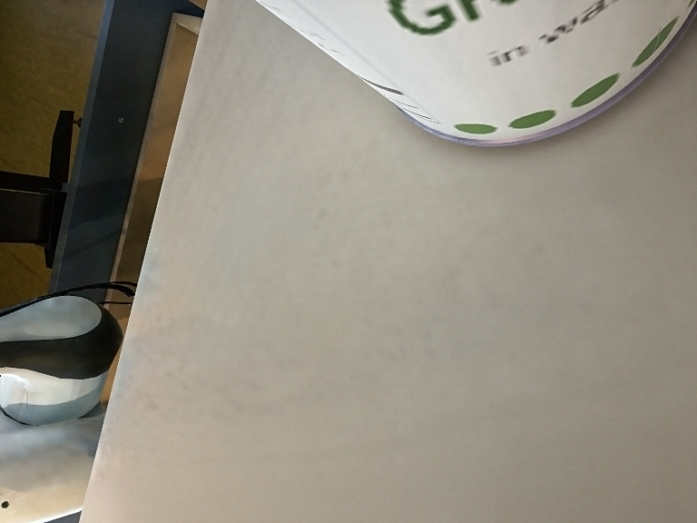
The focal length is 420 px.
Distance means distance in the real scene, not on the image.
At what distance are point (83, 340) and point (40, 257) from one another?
1954 mm

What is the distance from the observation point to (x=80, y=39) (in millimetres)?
1774

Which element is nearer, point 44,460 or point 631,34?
point 631,34

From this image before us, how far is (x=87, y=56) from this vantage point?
1.750m

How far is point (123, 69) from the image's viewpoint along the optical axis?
21.17 inches

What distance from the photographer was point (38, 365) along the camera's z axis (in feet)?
1.274

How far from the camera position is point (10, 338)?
15.08 inches

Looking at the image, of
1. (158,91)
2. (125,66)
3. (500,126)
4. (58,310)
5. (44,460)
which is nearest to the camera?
(500,126)

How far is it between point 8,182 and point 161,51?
1.307m

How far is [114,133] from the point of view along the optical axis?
0.560 metres

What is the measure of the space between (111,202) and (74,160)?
0.070m

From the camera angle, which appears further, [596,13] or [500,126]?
[500,126]

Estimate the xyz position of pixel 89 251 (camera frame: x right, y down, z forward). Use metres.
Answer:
(-0.364, -0.015, 0.596)

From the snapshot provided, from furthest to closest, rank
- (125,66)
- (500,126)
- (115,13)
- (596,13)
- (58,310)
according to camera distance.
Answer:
1. (125,66)
2. (115,13)
3. (58,310)
4. (500,126)
5. (596,13)

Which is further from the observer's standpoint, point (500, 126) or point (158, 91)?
point (158, 91)

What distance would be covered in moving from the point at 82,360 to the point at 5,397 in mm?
91

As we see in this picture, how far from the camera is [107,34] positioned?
507mm

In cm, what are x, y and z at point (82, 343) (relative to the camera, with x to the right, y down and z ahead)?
(-25.6, 7.9, 40.8)

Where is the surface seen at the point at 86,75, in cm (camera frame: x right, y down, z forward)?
(-108.3, -76.8, 175.6)

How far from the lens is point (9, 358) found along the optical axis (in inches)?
14.76

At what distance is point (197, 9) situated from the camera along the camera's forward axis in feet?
1.918

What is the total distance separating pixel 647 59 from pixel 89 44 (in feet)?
7.150

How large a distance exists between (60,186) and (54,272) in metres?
1.286
